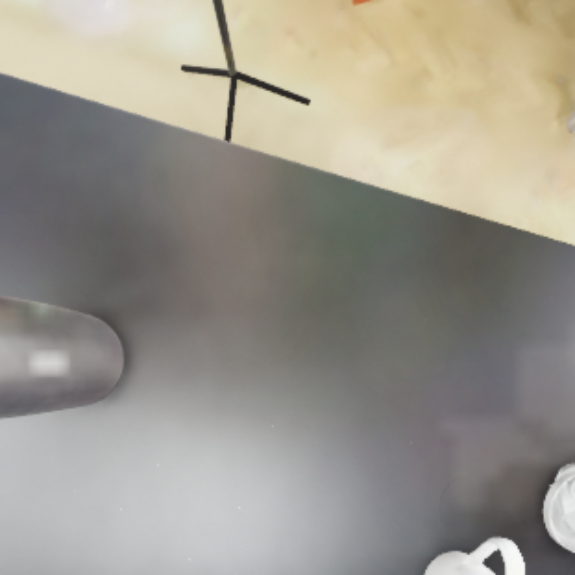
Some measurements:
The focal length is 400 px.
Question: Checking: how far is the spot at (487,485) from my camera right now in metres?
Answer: 0.385

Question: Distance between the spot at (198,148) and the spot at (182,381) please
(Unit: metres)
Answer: 0.247

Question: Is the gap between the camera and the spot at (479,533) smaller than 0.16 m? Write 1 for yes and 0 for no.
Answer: 0

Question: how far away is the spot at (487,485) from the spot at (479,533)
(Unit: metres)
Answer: 0.052

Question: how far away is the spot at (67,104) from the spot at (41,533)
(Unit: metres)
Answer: 0.440

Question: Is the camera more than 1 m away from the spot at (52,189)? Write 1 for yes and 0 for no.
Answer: 0

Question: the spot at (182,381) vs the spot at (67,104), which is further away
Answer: spot at (67,104)

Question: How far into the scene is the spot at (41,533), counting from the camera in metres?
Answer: 0.380

